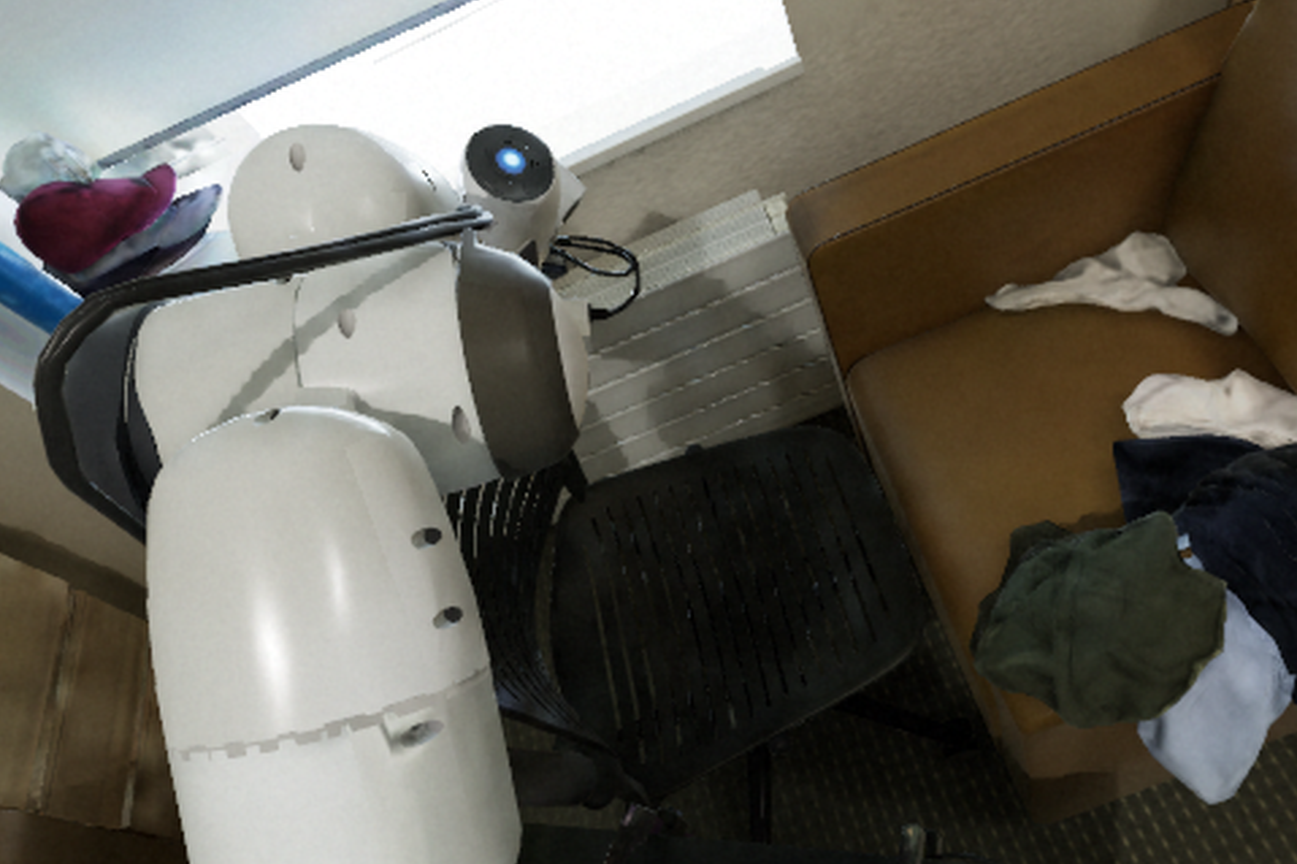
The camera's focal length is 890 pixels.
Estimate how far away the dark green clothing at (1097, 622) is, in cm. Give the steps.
Real size ≈ 17.5 cm
Edges: (1091, 531), (1105, 725)
Size in pixels = √((1105 − 1091)² + (725 − 531)²) = 195 px
Distance from the camera = focal length × real size ÷ size in pixels = 890 × 17.5 ÷ 195 = 79.9 cm
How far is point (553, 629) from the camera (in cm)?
124.7
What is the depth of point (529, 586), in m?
1.180
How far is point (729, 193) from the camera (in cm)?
139.4
